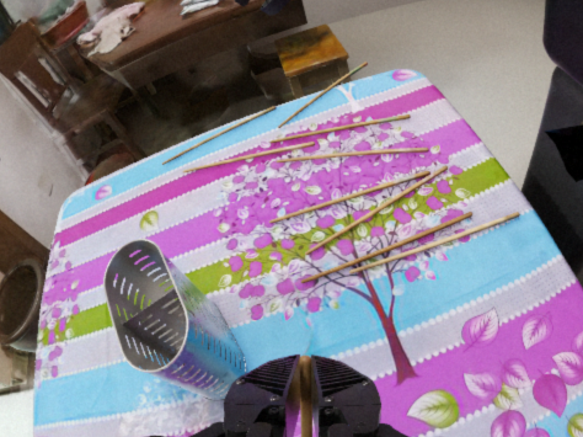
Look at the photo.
| the perforated metal utensil holder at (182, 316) L/R of the fingertips | left |
| the wooden chopstick at (470, 230) depth along approach from the gripper tips | 10 in |
| end effector lateral offset to the wooden chopstick at (470, 230) | right by 8 in |
| the perforated metal utensil holder forward distance from tips along the tool axis | 8 in |
